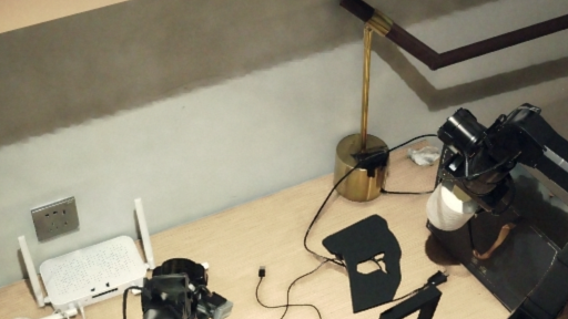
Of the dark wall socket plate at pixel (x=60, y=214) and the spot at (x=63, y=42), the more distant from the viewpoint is the dark wall socket plate at pixel (x=60, y=214).
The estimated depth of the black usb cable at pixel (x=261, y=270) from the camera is 1.86 m.
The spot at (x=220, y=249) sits 1.91 m from the camera.
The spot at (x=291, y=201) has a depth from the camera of 2.02 m.
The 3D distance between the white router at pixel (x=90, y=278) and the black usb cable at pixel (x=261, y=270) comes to 0.34 m.
